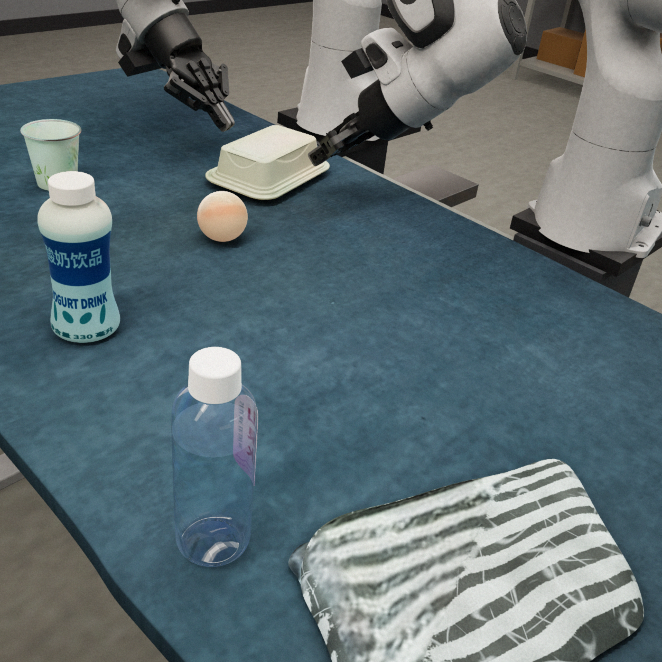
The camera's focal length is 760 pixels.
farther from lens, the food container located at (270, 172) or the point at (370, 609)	The food container located at (270, 172).
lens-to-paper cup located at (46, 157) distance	1.02 m.
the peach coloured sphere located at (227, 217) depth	0.94 m.
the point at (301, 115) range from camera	1.32 m.
